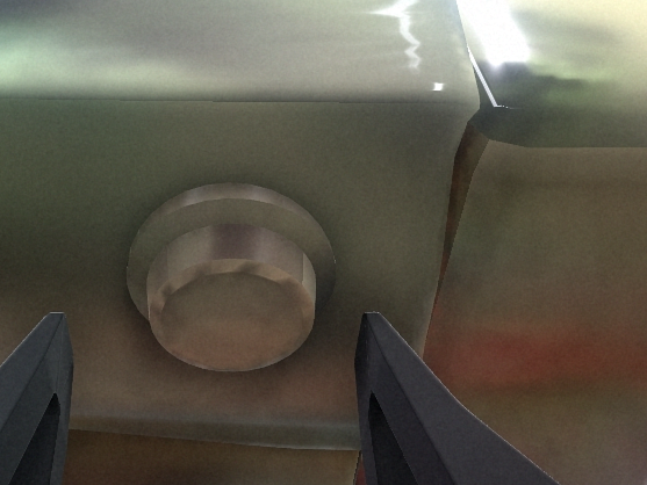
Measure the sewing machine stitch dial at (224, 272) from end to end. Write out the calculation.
Physical span ≈ 3.6 cm
Edge pixels: (141, 225), (313, 323)
Apparent span = √((313 − 141)² + (323 − 225)²) = 198 px
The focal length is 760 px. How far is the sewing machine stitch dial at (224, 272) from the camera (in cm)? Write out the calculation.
Distance from the camera = focal length × physical span ÷ apparent span = 760 × 3.6 ÷ 198 = 13.8 cm
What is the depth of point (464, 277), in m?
0.144
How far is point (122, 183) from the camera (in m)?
0.135
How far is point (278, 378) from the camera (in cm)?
16.4
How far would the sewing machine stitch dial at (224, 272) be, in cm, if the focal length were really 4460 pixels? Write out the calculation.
Distance from the camera = focal length × physical span ÷ apparent span = 4460 × 3.6 ÷ 198 = 81.1 cm
